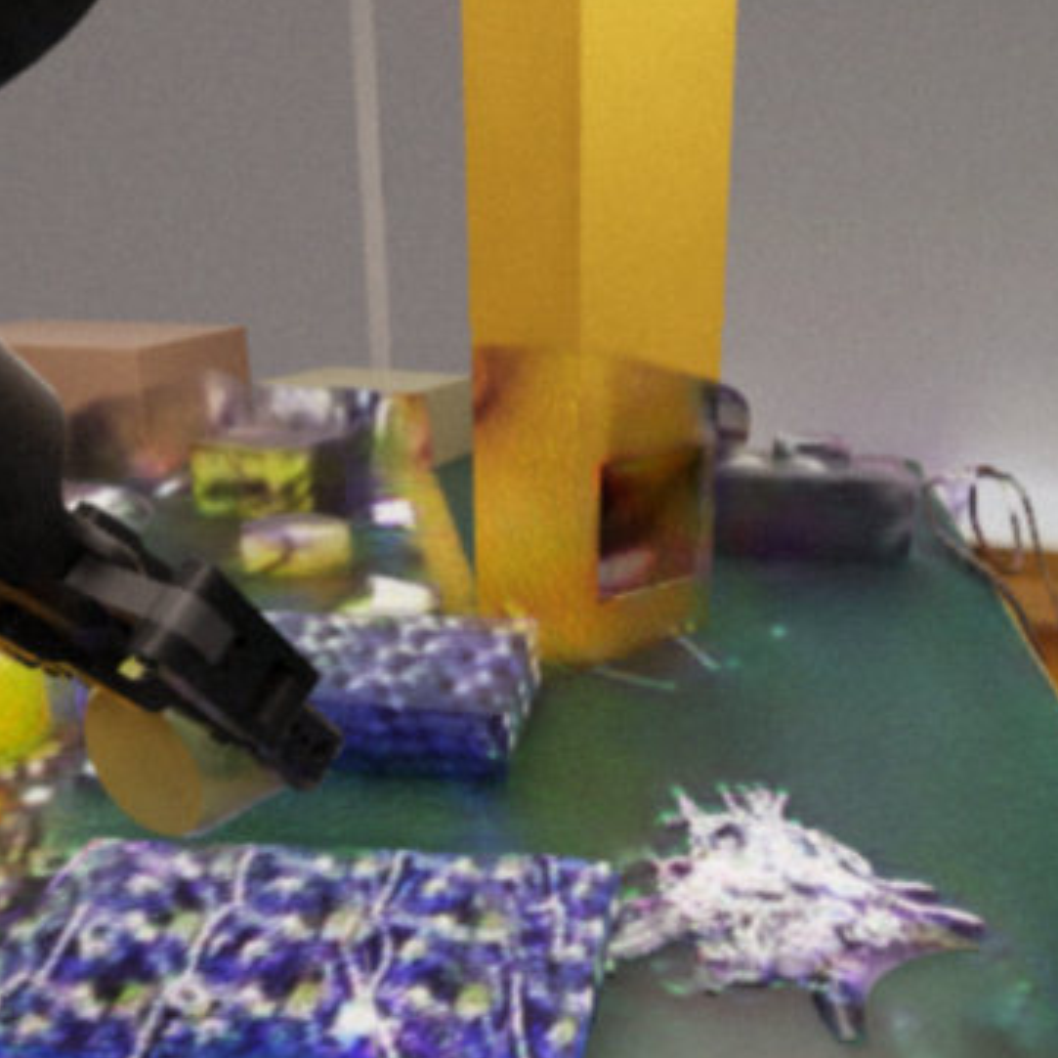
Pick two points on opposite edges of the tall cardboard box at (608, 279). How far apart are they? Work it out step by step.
Physical span: about 15.3 cm
Edges: (468, 279), (723, 279)
Apparent span = 723 - 468 = 255 px
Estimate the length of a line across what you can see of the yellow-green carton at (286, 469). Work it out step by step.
Physical span: about 13.5 cm
Edges: (193, 480), (345, 463)
Apparent span = sqrt((345 - 193)^2 + (480 - 463)^2) = 153 px
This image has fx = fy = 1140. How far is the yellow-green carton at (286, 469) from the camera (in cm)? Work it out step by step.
Distance = focal length * physical span / apparent span = 1140 * 13.5 / 153 = 100.6 cm
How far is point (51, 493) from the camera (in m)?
0.253
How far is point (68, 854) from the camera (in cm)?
48.2
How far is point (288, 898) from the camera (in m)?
0.423
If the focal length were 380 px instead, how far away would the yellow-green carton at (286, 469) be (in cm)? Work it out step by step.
Distance = focal length * physical span / apparent span = 380 * 13.5 / 153 = 33.5 cm
